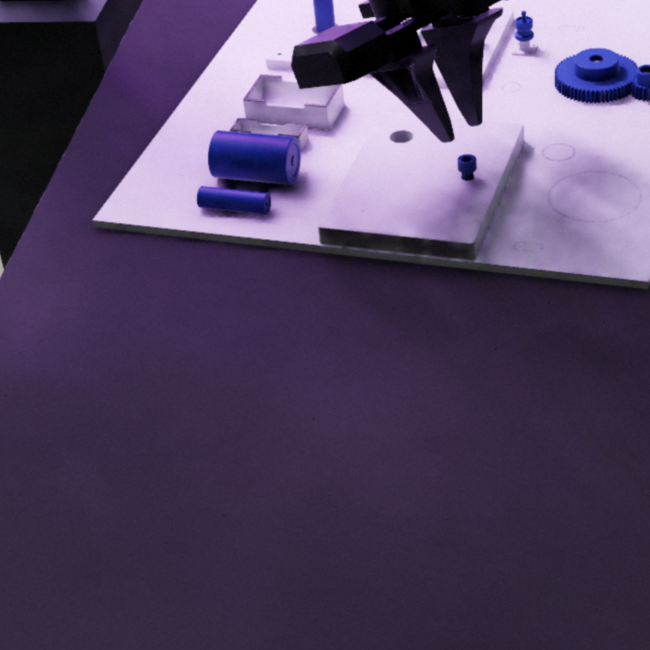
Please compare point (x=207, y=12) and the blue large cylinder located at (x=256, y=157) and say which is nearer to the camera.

The blue large cylinder located at (x=256, y=157) is closer to the camera.

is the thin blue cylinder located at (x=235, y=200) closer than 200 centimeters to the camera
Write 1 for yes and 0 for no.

1

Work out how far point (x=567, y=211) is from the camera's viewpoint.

Its depth is about 108.5 centimeters.

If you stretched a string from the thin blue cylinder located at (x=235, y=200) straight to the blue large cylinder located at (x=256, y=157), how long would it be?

My estimate is 3.7 centimeters.

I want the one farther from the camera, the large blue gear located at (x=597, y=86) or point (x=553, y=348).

It would be the large blue gear located at (x=597, y=86).

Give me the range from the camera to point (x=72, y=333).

About 103.9 centimeters.

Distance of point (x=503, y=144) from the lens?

It's about 113.3 centimeters away.

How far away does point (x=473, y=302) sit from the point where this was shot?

Its depth is about 102.5 centimeters.

